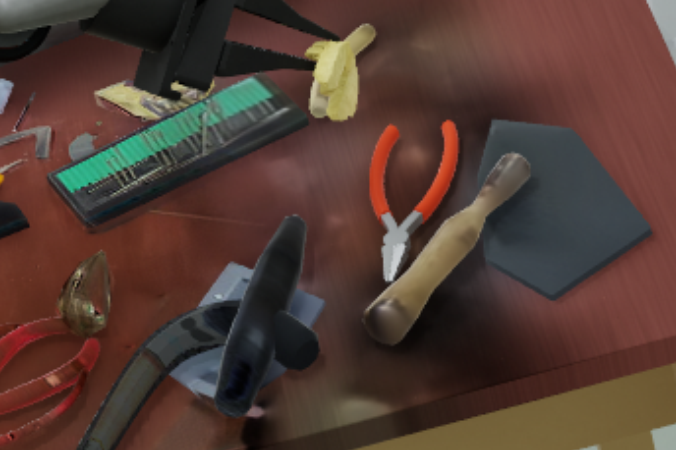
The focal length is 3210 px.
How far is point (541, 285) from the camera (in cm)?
178.9
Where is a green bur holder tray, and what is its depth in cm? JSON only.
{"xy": [154, 150], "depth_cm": 198.0}
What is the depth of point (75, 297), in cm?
186.5
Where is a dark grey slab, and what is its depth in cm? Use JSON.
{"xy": [525, 236], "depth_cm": 182.3}
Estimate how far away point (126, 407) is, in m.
1.776
